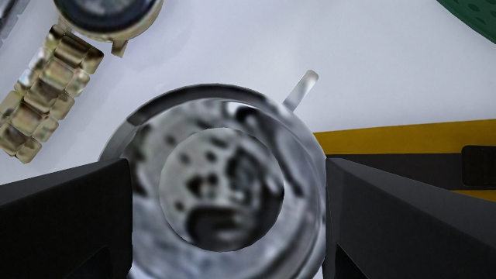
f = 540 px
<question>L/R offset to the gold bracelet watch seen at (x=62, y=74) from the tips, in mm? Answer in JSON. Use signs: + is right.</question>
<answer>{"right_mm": -49}</answer>
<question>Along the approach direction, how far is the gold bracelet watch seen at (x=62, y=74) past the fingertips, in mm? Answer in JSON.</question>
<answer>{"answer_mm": 75}</answer>
